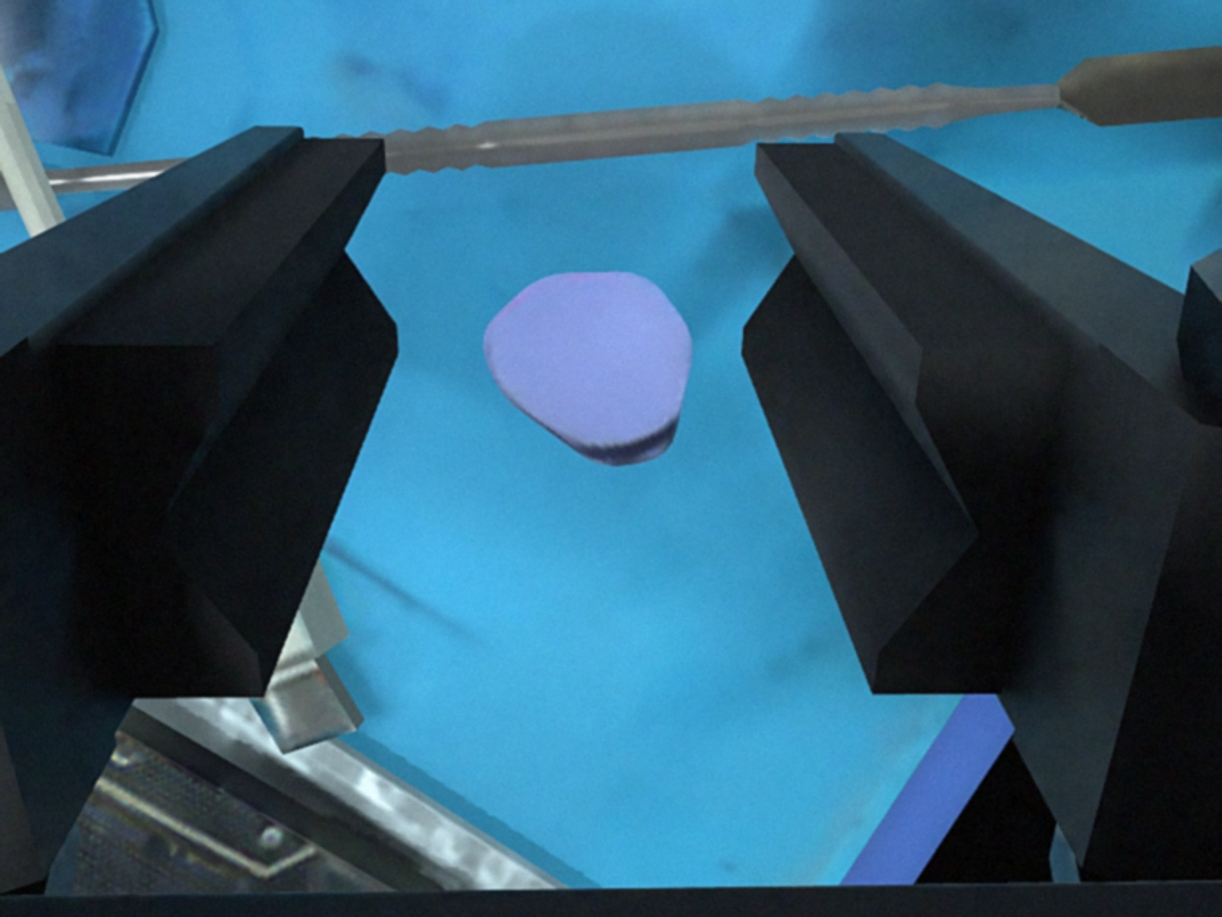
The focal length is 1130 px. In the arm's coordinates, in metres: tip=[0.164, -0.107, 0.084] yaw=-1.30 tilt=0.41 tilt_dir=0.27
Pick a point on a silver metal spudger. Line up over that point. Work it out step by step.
Silver metal spudger: pixel (1163, 97)
Where the gripper would land: (570, 269)
Error right in the picture ≈ 0.063 m
Error up in the picture ≈ 0.019 m
Picture right, in the arm's axes = (cos(yaw), sin(yaw)) = (cos(-1.30), sin(-1.30)) = (0.267, -0.964)
Picture up, in the arm's axes = (-sin(yaw), cos(yaw)) = (0.964, 0.267)
Move = error right × picture right + error up × picture up = 0.063 × (0.267, -0.964) + 0.019 × (0.964, 0.267) = (0.035, -0.056) m
Target = tip + move = (0.164, -0.107) + (0.035, -0.056) = (0.199, -0.163) m
Distance to move = √(0.035² + (-0.056)²) = 0.066 m
Lined up already (within 0.02 m)? 0.066 ≥ 0.02, so no
